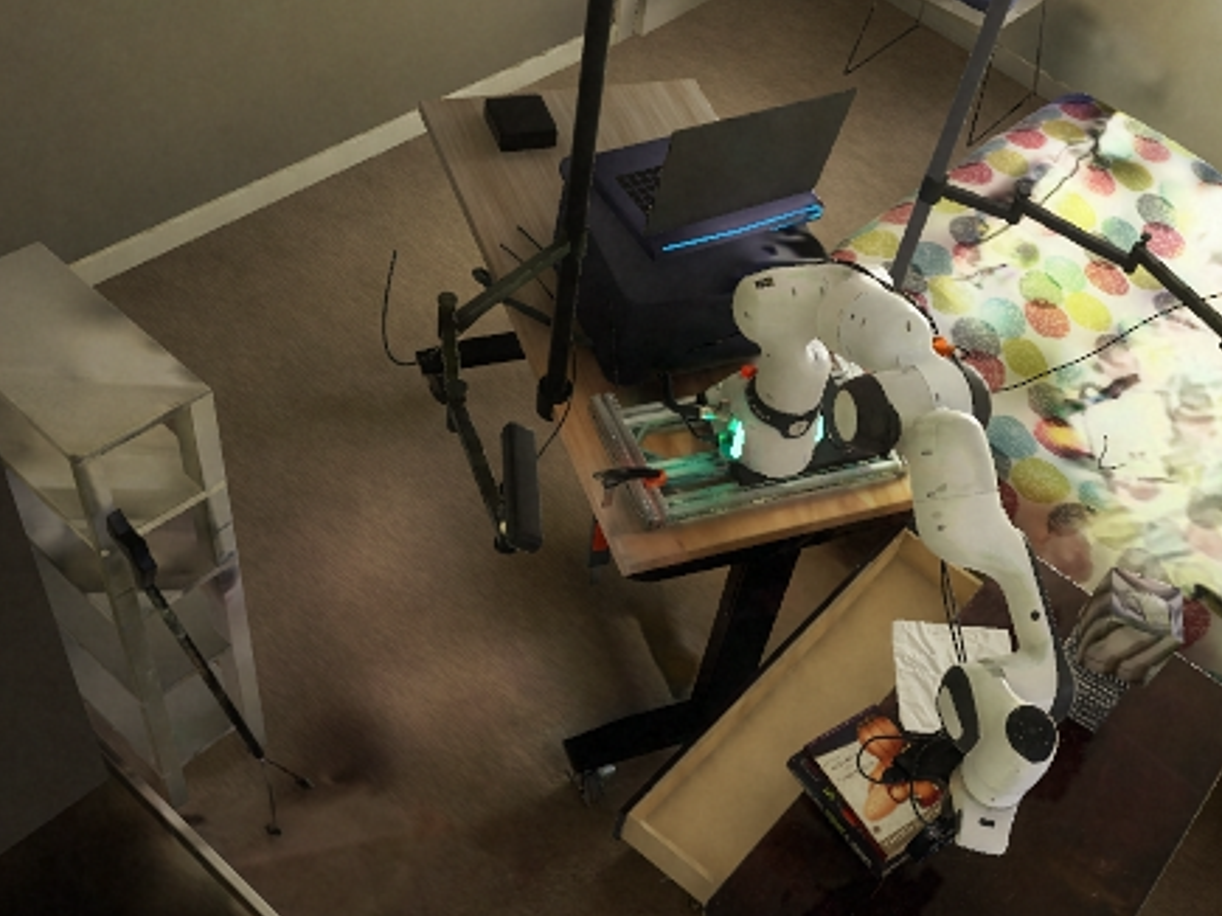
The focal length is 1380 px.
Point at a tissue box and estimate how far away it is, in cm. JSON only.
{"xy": [1125, 616], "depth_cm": 203.4}
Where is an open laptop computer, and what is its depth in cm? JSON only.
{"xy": [726, 200], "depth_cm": 237.0}
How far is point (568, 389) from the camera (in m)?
2.392
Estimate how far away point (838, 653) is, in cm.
234.9
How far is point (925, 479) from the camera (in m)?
1.741
